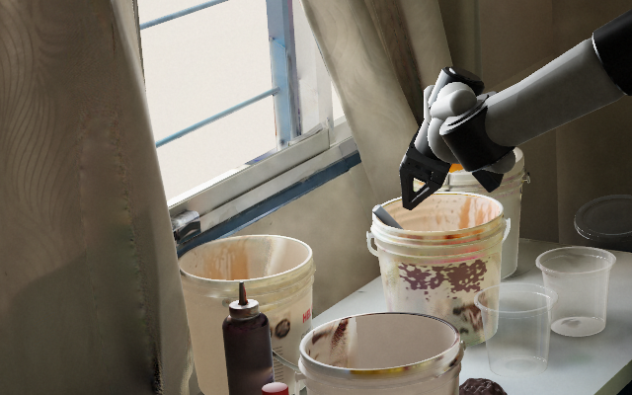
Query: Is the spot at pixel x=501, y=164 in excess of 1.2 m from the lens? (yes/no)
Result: Yes
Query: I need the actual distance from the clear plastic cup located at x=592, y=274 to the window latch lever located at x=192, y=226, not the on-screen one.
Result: 0.59 m
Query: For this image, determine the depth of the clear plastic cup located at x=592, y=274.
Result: 2.61 m
